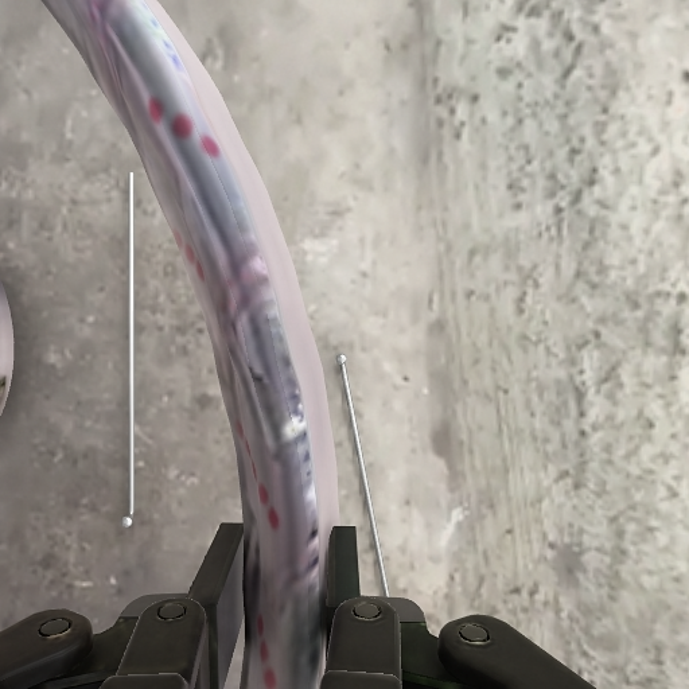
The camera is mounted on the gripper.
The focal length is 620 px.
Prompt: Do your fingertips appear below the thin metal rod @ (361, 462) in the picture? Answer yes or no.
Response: Yes

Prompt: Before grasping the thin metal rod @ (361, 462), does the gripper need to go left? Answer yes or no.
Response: No

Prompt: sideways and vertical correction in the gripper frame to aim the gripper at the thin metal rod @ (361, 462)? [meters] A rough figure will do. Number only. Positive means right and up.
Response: (0.02, -0.02)

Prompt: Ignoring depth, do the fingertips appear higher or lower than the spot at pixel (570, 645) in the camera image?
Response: Higher

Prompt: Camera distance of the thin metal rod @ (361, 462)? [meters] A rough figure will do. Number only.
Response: 0.29

